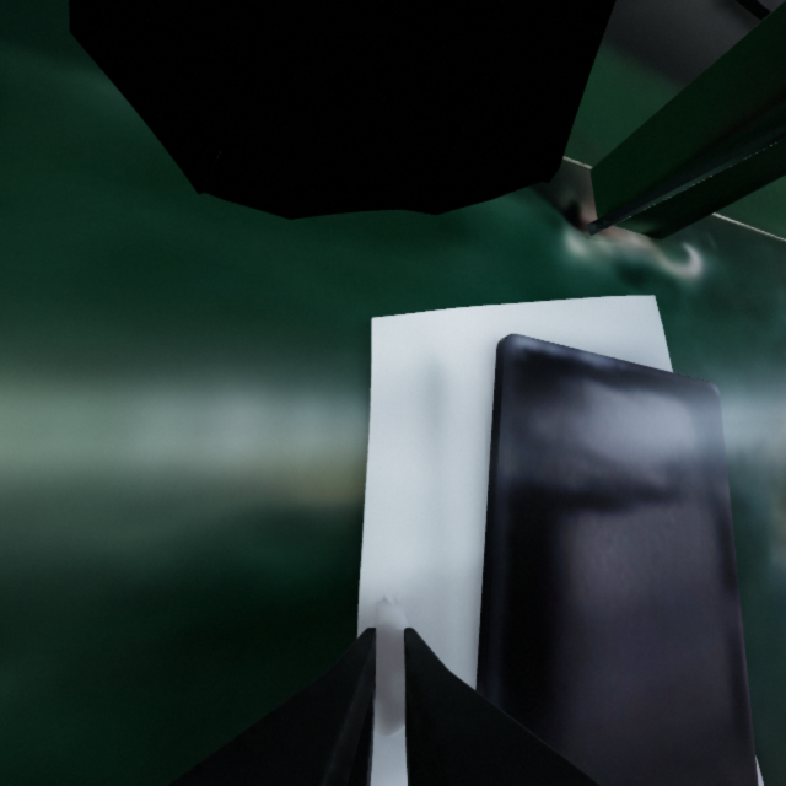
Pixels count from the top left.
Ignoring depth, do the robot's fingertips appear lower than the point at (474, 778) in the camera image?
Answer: no
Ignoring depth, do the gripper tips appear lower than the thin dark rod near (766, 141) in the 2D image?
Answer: yes
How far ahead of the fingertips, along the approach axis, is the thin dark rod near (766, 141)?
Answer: 0.7 inches
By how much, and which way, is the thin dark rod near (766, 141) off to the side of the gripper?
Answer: 5.8 inches to the right
